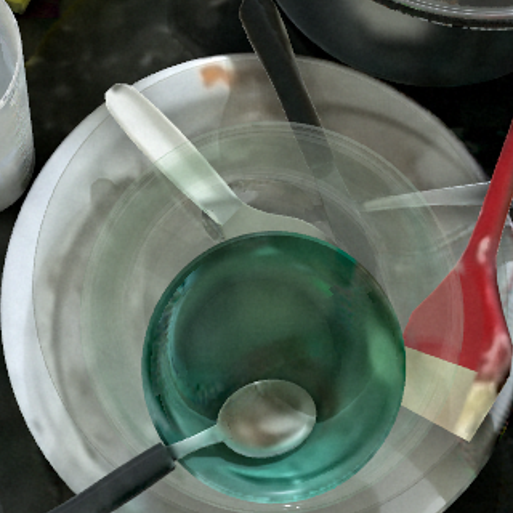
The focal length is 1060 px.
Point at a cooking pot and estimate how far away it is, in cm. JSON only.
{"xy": [327, 21], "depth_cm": 58.0}
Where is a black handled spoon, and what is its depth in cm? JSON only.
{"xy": [282, 422], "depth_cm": 50.7}
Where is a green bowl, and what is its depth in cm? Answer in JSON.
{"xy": [300, 319], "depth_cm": 52.3}
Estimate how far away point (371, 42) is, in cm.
57.2
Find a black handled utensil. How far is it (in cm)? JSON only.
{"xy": [262, 37], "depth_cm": 54.7}
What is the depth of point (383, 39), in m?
0.563
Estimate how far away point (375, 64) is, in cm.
59.5
